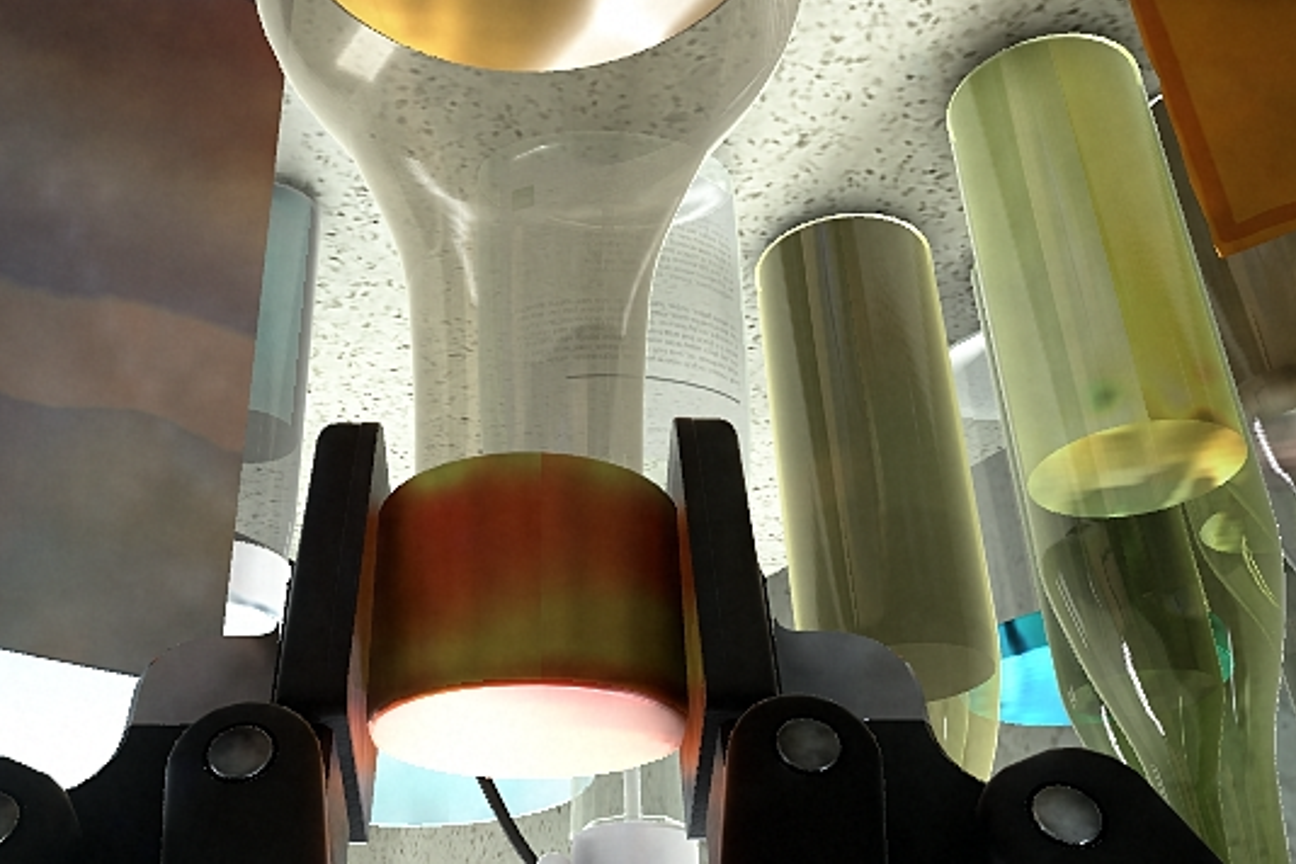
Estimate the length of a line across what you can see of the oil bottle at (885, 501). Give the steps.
Physical size ≈ 6.2 cm
Opposite edges: (781, 519), (972, 487)
Apparent size = sqrt((972 - 781)^2 + (519 - 487)^2) = 194 px
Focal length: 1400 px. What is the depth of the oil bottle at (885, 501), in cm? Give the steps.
Depth = focal length * physical size / apparent size = 1400 * 6.2 / 194 = 44.7 cm
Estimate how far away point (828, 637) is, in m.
0.122
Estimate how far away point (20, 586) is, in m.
0.163
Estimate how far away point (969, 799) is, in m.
0.110
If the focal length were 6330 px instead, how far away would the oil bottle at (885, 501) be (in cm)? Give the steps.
Depth = focal length * physical size / apparent size = 6330 * 6.2 / 194 = 202.3 cm
